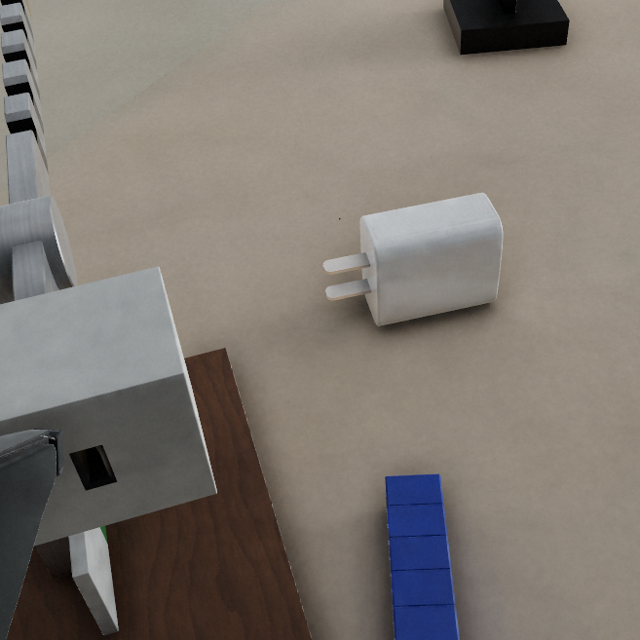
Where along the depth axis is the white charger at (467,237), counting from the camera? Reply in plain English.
The z-distance from the camera to the white charger at (467,237) is 293 millimetres.
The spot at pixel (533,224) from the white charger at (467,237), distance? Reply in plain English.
The actual distance between the spot at pixel (533,224) and the white charger at (467,237) is close to 72 millimetres.
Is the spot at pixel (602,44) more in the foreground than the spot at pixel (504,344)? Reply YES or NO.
NO
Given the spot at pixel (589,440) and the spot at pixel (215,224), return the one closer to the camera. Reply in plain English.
Of the two, the spot at pixel (589,440) and the spot at pixel (215,224), the one nearest the camera is the spot at pixel (589,440).
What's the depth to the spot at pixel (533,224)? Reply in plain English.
In camera coordinates, the spot at pixel (533,224) has a depth of 354 millimetres.
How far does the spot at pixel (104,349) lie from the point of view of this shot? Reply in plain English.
The spot at pixel (104,349) has a depth from the camera of 136 millimetres.
